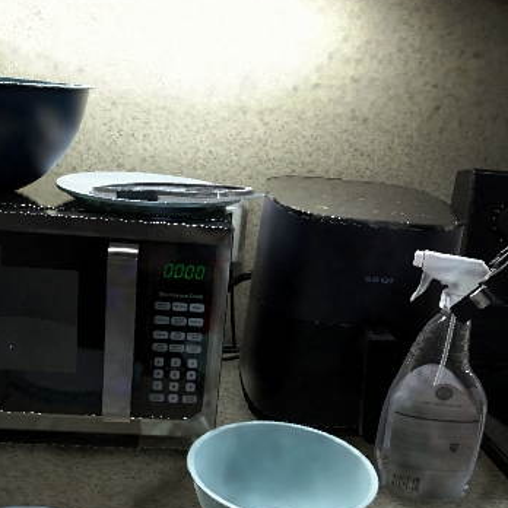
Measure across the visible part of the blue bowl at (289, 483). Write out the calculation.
Actual span ≈ 16.9 cm
Opposite edges: (195, 490), (378, 490)
Apparent span = 378 − 195 = 183 px
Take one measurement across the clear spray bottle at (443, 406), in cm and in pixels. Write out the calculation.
Actual span ≈ 10.9 cm
Opposite edges: (387, 395), (485, 415)
Apparent span = √((485 − 387)² + (415 − 395)²) = 100 px
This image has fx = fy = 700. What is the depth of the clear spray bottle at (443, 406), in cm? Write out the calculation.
Distance from the camera = focal length × actual span ÷ apparent span = 700 × 10.9 ÷ 100 = 76.3 cm
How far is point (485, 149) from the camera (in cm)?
111.2
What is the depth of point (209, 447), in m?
0.721
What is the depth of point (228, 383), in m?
1.049
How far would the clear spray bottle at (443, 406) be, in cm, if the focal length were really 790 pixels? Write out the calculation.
Distance from the camera = focal length × actual span ÷ apparent span = 790 × 10.9 ÷ 100 = 86.1 cm
